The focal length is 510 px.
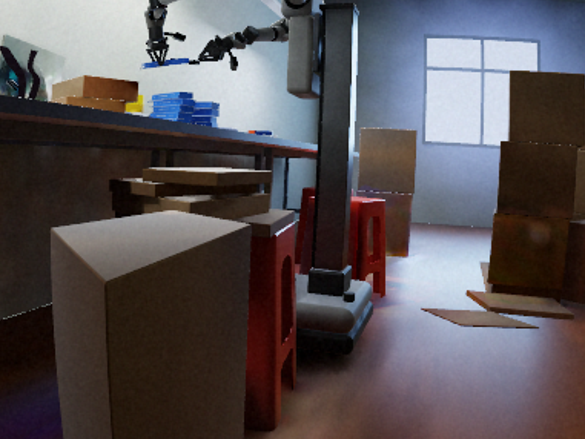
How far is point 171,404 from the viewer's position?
49.9 centimetres

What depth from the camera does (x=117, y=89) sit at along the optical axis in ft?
4.959

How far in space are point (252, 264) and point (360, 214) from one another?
3.932 ft

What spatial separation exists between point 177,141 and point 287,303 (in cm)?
66.6

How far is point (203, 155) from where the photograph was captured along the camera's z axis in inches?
131.14

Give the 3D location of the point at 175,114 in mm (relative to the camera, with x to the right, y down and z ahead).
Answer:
(-388, -350, 1640)

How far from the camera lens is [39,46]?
1794mm

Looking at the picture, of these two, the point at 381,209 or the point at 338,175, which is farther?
the point at 381,209

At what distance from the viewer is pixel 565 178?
2.314m

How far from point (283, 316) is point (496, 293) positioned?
59.10 inches

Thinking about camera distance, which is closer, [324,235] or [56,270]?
[56,270]

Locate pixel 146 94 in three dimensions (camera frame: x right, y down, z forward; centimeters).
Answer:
(-78.5, -67.3, 260.5)

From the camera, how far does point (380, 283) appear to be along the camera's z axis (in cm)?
257.8

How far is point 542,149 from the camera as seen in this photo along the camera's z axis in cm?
234.7

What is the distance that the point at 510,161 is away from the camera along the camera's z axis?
7.938ft

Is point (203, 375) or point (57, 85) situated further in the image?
point (57, 85)

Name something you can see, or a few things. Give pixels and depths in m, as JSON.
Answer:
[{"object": "brown cardboard box", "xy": [525, 252], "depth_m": 2.437}]

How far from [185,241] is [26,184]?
1576 mm
